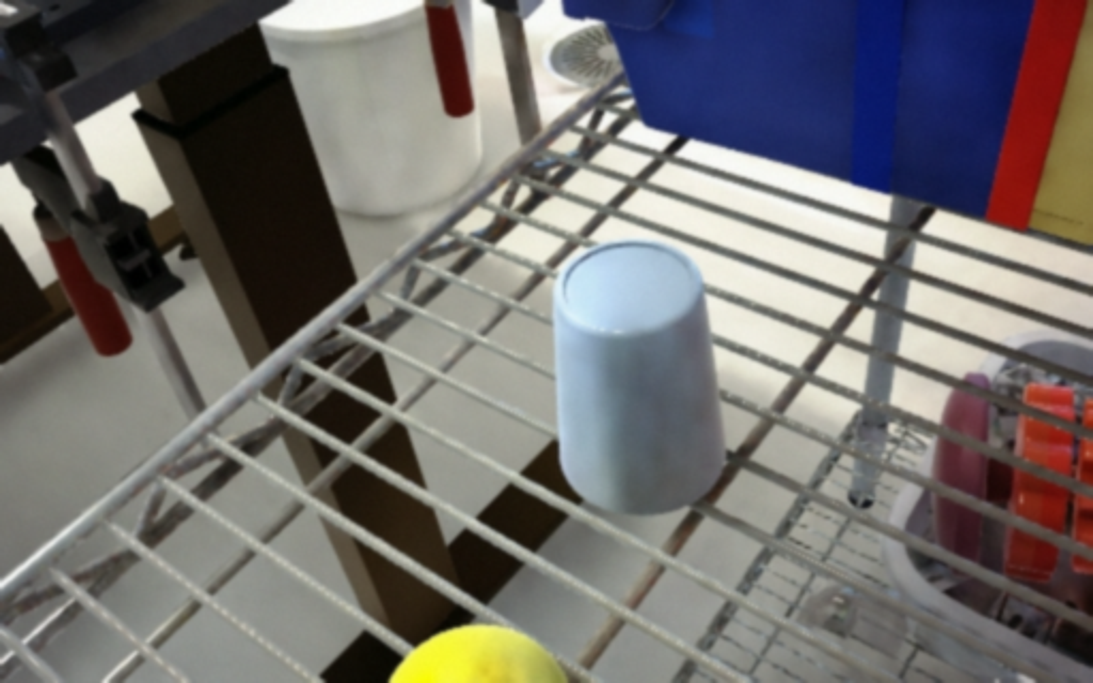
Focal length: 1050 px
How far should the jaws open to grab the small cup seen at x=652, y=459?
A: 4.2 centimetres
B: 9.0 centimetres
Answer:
A
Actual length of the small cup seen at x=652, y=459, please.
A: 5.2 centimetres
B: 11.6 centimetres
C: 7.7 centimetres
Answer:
C
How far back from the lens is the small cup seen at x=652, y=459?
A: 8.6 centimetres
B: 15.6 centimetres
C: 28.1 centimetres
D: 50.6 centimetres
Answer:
C
